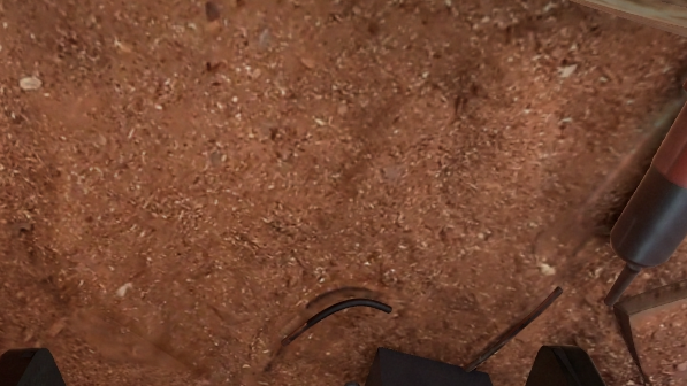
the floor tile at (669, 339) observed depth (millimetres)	539
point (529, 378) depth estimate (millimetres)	92
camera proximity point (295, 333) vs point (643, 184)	point (643, 184)
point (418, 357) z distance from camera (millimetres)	576
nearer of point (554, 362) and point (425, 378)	point (554, 362)
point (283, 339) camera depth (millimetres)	567
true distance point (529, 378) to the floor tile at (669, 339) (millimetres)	555
